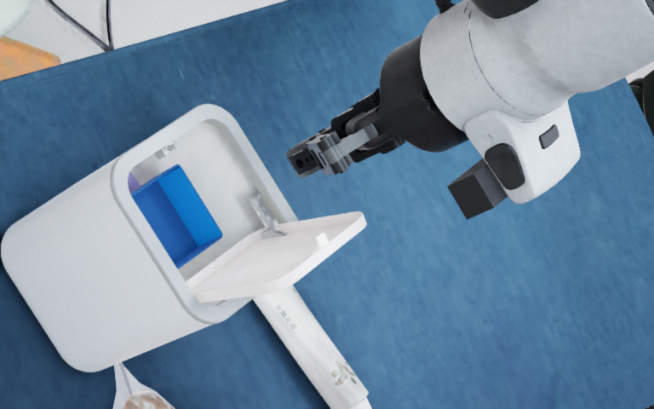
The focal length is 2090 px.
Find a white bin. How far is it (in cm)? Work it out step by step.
Pixel: (145, 305)
Edge pixels: (41, 324), (271, 178)
Apparent span = sqrt((271 - 41)^2 + (324 - 178)^2) = 272 px
Physical span ≈ 20.8 cm
Distance from the camera = focal length * physical span / apparent span = 2090 * 20.8 / 272 = 159.8 cm
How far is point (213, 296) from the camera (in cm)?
148.5
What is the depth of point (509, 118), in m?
1.301
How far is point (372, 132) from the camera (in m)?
1.366
